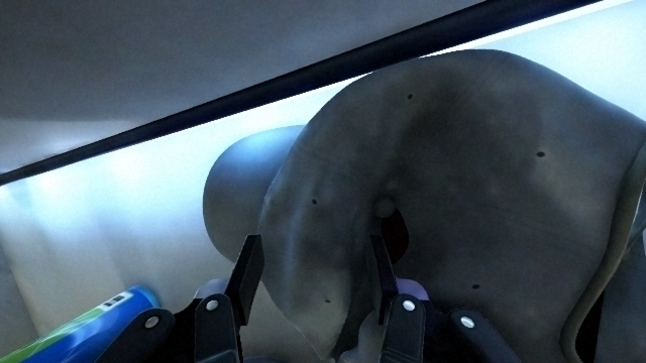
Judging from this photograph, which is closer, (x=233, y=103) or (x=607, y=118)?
(x=607, y=118)

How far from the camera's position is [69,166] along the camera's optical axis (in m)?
0.340

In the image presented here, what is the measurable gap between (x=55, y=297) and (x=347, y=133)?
26.63 inches

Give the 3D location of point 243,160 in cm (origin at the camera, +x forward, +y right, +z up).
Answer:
(19.3, -6.3, 1.6)

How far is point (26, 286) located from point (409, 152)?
0.800 metres

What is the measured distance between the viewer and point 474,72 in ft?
0.310

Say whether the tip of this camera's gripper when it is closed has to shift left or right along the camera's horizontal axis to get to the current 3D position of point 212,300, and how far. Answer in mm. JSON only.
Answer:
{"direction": "left", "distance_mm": 36}

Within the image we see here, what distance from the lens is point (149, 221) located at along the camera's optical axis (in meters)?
0.295

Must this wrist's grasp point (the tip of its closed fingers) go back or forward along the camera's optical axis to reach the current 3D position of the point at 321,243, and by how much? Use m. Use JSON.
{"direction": "back", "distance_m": 0.022}

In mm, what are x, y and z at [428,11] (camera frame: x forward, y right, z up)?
(95, 41, 67)

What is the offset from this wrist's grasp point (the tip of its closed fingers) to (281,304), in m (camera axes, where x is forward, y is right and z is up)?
(0.028, -0.024, -0.049)

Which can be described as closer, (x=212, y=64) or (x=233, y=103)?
(x=212, y=64)

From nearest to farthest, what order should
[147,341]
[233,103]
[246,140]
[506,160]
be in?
[147,341]
[506,160]
[233,103]
[246,140]

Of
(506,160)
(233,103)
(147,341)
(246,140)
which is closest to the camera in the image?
(147,341)

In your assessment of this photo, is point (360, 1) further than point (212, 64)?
No

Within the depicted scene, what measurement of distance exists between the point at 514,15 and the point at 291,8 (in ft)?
0.286

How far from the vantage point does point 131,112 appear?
148mm

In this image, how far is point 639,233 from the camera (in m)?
0.093

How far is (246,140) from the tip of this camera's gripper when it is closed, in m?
0.114

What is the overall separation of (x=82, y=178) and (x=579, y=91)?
0.493 m

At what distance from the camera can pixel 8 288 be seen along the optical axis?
51.6cm

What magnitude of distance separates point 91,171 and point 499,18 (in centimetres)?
44.1

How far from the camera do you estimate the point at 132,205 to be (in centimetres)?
30.1

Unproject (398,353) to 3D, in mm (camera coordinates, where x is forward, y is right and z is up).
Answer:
(73, 23, -52)

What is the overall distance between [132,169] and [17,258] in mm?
478

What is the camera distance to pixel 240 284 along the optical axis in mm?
99

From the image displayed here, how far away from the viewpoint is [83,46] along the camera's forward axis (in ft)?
0.232
